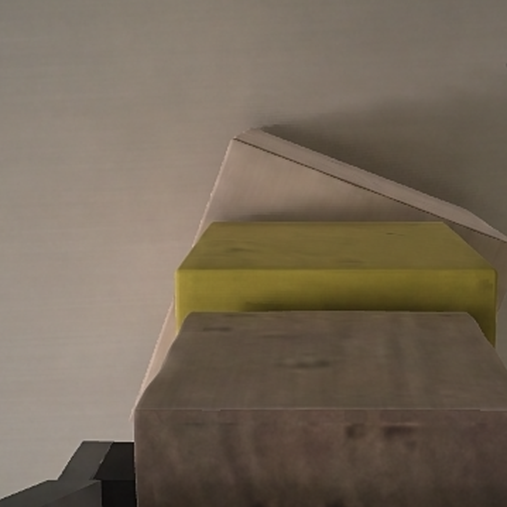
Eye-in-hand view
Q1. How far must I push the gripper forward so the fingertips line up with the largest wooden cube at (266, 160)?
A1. 85 millimeters

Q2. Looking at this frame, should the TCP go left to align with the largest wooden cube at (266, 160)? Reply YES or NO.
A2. YES

